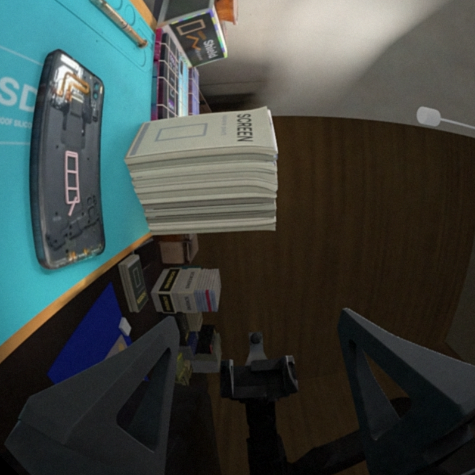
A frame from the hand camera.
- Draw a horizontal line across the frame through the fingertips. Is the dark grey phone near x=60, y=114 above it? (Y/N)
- Y
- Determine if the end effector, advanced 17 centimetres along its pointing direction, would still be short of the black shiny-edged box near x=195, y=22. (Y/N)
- Y
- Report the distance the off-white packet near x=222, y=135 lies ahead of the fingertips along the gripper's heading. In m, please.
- 0.177 metres
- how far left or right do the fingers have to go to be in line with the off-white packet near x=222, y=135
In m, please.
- 0.031 metres to the left
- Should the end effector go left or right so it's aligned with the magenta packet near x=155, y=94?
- left
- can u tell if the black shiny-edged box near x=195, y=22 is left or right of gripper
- left
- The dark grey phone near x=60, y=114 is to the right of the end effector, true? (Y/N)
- N
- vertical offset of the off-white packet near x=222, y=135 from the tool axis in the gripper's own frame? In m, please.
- 0.079 metres up
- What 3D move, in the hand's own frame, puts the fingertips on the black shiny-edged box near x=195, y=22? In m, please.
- 0.089 metres to the left, 0.279 metres up and 0.311 metres forward
